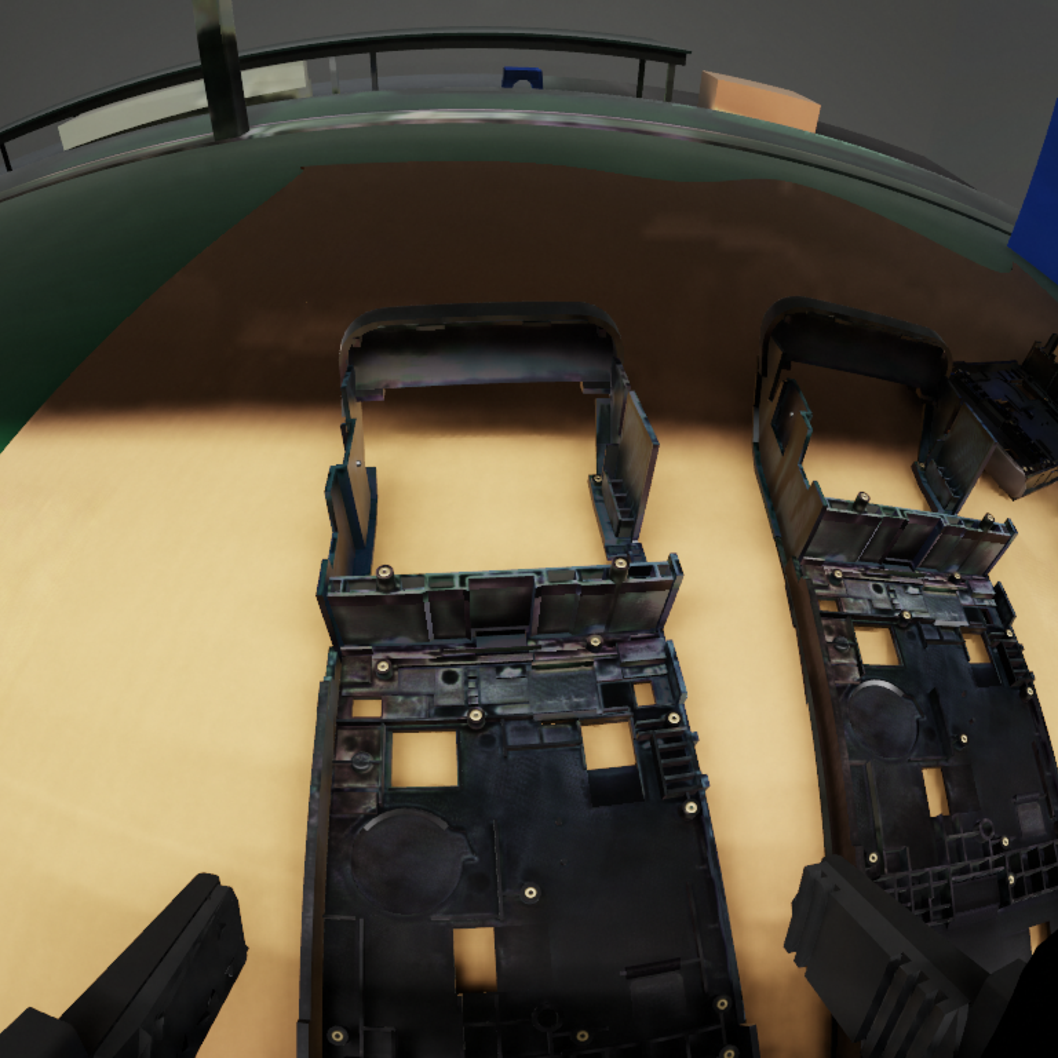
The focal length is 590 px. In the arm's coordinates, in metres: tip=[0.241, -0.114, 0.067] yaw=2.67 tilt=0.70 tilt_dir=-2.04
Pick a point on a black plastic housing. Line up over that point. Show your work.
Black plastic housing: pixel (608, 942)
Where the gripper would land: (521, 941)
Offset right in the picture ≈ 0.015 m
Offset up in the picture ≈ 0.000 m
Picture right, in the arm's axes = (cos(yaw), sin(yaw)) = (cos(2.67), sin(2.67)) = (-0.891, 0.454)
Picture up, in the arm's axes = (-sin(yaw), cos(yaw)) = (-0.454, -0.891)
Move = offset right * picture right + offset up * picture up = 0.015 * (-0.891, 0.454) + 0.000 * (-0.454, -0.891) = (-0.013, 0.007) m
New position = tip + move = (0.241, -0.114) + (-0.013, 0.007) = (0.228, -0.107) m
Distance to move = sqrt((-0.013)^2 + 0.007^2) = 0.015 m
Lined up before the move (within 0.02 m)? 0.015 < 0.02, so yes
